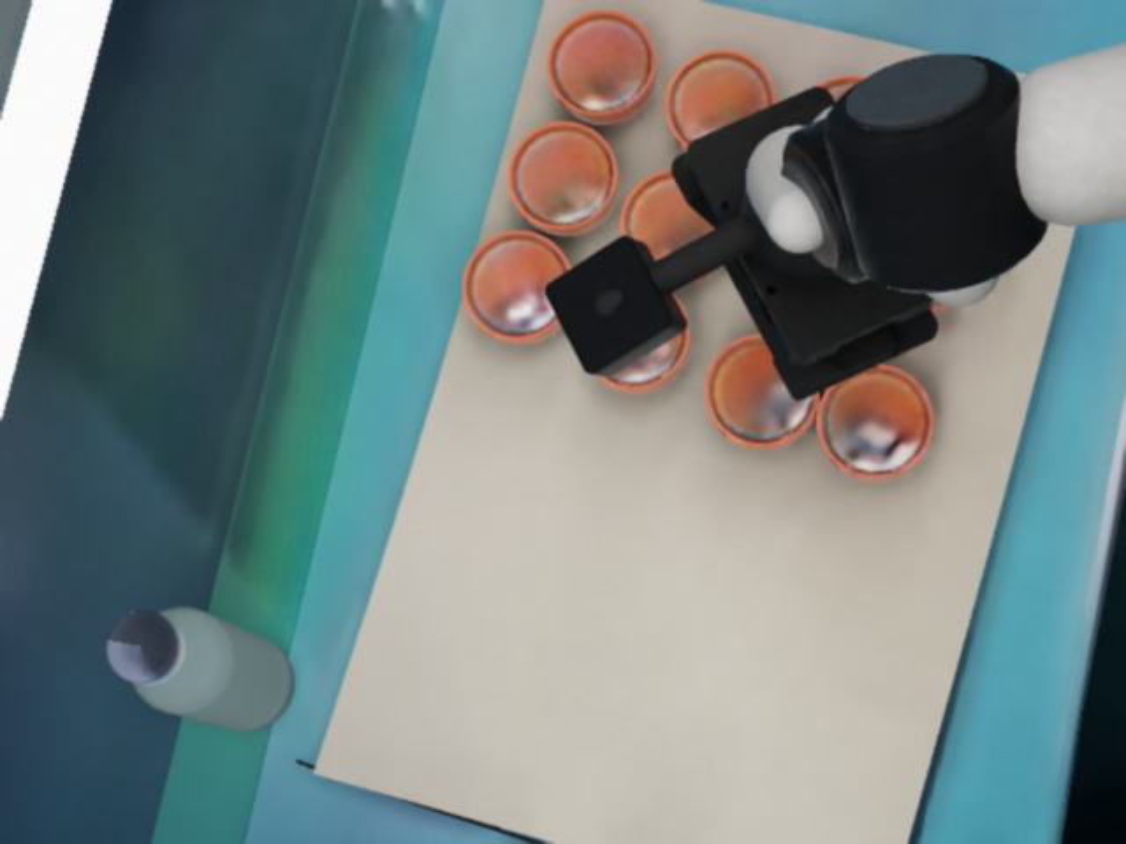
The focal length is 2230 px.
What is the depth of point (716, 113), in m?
1.126
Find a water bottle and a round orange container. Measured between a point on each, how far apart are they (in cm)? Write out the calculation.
Water bottle: at (197, 644), depth ≈ 100.1 cm
Round orange container: at (512, 273), depth ≈ 112.4 cm
Difference across the image ≈ 22.3 cm
Depth difference = 112.4 - 100.1 = 12.3 cm
Total distance = sqrt(difference across the image^2 + depth difference^2) = sqrt(22.3^2 + 12.3^2) = 25.5 cm
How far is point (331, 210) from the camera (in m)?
1.186
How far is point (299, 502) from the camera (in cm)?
115.4
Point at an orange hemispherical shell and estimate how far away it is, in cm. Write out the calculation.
Location: (868, 422)
Edge pixels: (825, 450), (930, 401)
Span in pixels = sqrt((930 - 825)^2 + (450 - 401)^2) = 116 px
True span ≈ 5.6 cm
Depth = focal length * true span / span in pixels = 2230 * 5.6 / 116 = 107.7 cm
